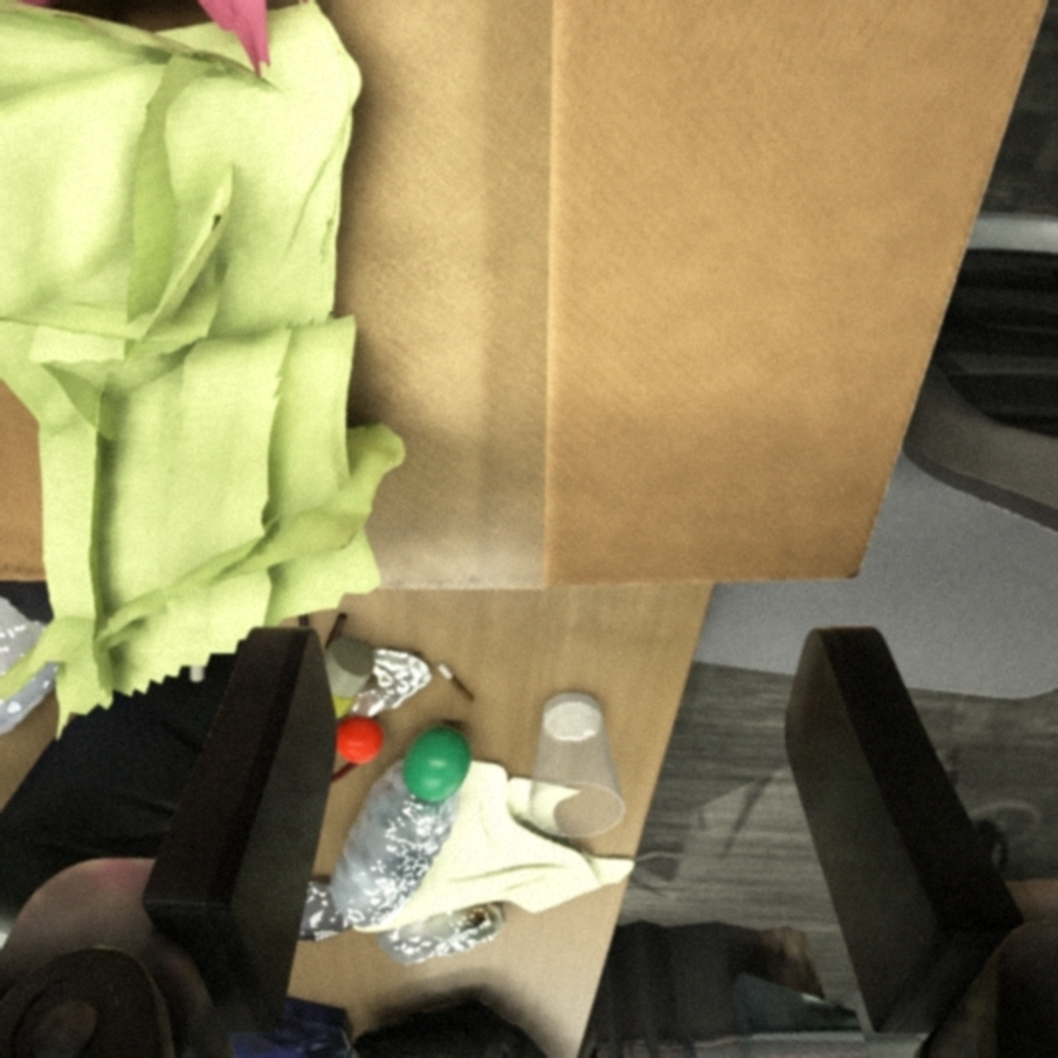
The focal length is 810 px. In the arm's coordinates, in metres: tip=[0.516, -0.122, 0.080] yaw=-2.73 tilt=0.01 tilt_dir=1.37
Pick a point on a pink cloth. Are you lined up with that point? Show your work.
Pink cloth: pixel (248, 22)
Going straight down, the gripper lands at: (545, 220)
Offset right in the image: about -0.067 m
Offset up in the image: about 0.054 m
Image right, in the arm's axes = (cos(yaw), sin(yaw)) = (cos(-2.73), sin(-2.73)) = (-0.916, -0.400)
Image up, in the arm's axes = (-sin(yaw), cos(yaw)) = (0.400, -0.916)
Move = offset right * image right + offset up * image up = -0.067 * (-0.916, -0.400) + 0.054 * (0.400, -0.916) = (0.083, -0.023) m
Goal = tip + move = (0.516, -0.122) + (0.083, -0.023) = (0.599, -0.145) m
Distance to move = sqrt(0.083^2 + (-0.023)^2) = 0.086 m
Lined up (within 0.02 m)? 0.086 >= 0.02, so no
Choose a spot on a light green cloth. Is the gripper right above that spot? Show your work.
Light green cloth: pixel (237, 450)
Going straight down, the gripper lands at: (545, 220)
Offset right in the image: about -0.085 m
Offset up in the image: about -0.044 m
Image right, in the arm's axes = (cos(yaw), sin(yaw)) = (cos(-2.73), sin(-2.73)) = (-0.916, -0.400)
Image up, in the arm's axes = (-sin(yaw), cos(yaw)) = (0.400, -0.916)
Move = offset right * image right + offset up * image up = -0.085 * (-0.916, -0.400) + (-0.044) * (0.400, -0.916) = (0.060, 0.074) m
Goal = tip + move = (0.516, -0.122) + (0.060, 0.074) = (0.576, -0.048) m
Distance to move = sqrt(0.060^2 + 0.074^2) = 0.095 m
Lined up (within 0.02 m)? 0.095 >= 0.02, so no
